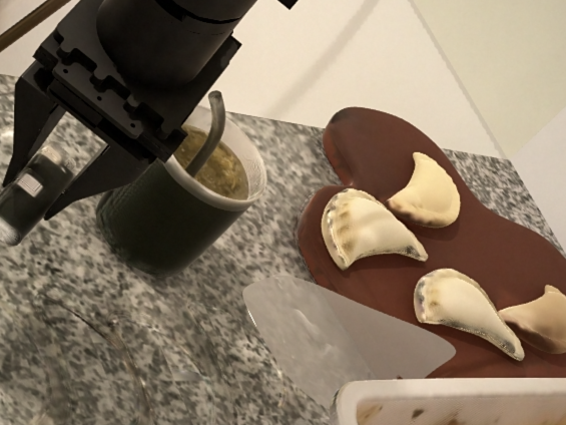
1. How far is the metal drinking straw at (215, 133) to the translucent plastic sheet at (294, 312)?
Looks like 17.8 cm.
2. How far is the uncooked empanada at (378, 231) to the spot at pixel (139, 192)?
Looks like 21.6 cm.
3. How far is the spot at pixel (381, 220) to the spot at pixel (213, 114)?
Looks like 24.9 cm.
4. How far is the spot at pixel (467, 361) to the spot at pixel (119, 101)?
Looks like 43.2 cm.
5. How far is the spot at pixel (228, 38) to the spot at pixel (507, 341)?
Looks like 41.5 cm.
6. In this picture, how far from the camera is the translucent plastic sheet at (294, 312)?
It's roughly 97.2 cm from the lens.
7. How far is the spot at pixel (139, 192) from me, looking through this camera?
I'd say 88.4 cm.
